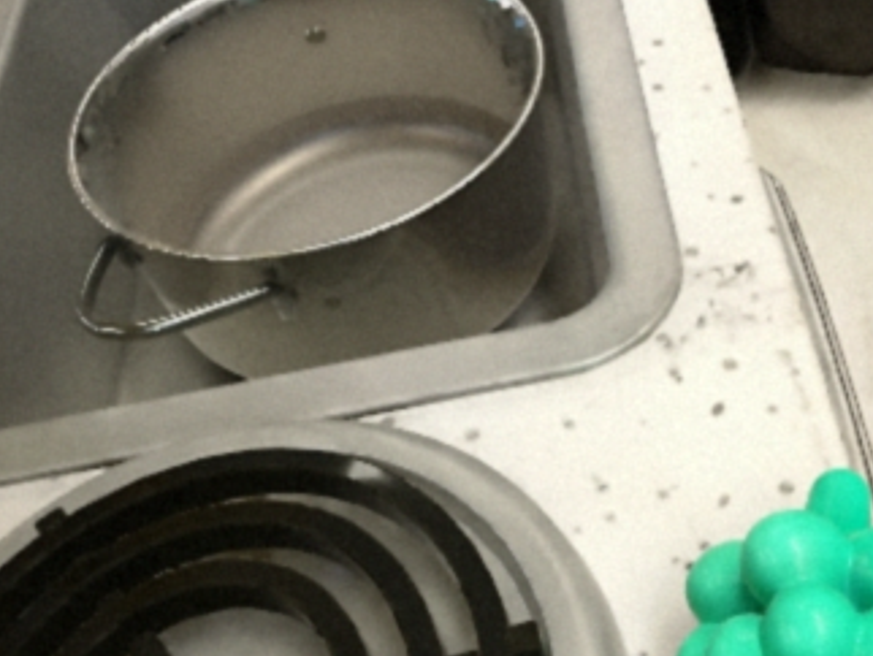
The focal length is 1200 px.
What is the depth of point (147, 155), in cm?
35.5
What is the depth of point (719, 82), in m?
0.29
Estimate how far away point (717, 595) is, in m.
0.17
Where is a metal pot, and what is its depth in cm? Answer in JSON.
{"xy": [418, 145], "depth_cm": 39.7}
